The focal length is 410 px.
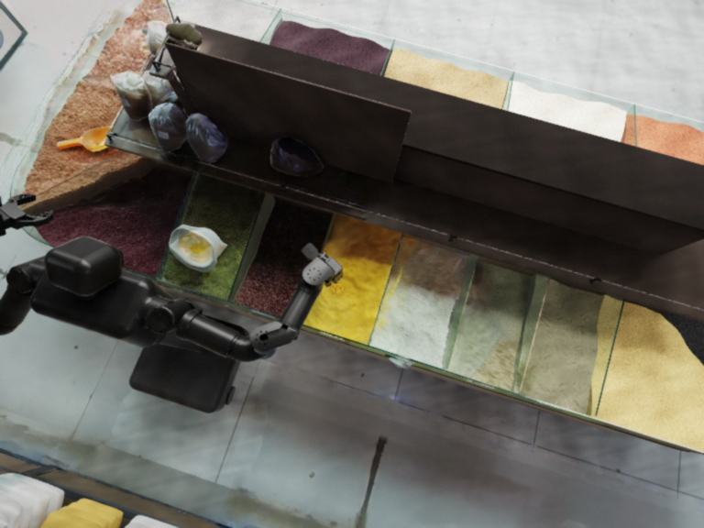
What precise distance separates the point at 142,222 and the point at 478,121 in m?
1.506

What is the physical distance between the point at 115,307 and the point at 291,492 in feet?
4.889

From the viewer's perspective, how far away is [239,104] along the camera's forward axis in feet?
4.700

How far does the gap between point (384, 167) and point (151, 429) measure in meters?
1.873

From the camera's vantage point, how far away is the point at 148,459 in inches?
85.19

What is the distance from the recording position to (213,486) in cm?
213.6

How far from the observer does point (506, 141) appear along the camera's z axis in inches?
54.65

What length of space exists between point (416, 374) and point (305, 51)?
1833 millimetres

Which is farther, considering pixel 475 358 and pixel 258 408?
pixel 258 408

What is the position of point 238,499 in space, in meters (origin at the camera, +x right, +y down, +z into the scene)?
(-0.590, 1.225, 2.119)

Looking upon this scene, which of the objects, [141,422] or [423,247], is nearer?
[423,247]

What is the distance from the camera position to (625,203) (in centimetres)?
133.8

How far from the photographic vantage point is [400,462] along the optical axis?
2.201 meters

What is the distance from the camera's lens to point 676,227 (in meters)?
1.376

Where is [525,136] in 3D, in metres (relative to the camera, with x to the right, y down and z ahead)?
(0.597, -0.439, 1.397)

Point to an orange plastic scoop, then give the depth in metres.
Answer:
(93, 144), 1.889 metres

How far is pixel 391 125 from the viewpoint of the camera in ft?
4.229

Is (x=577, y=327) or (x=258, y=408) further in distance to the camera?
(x=258, y=408)
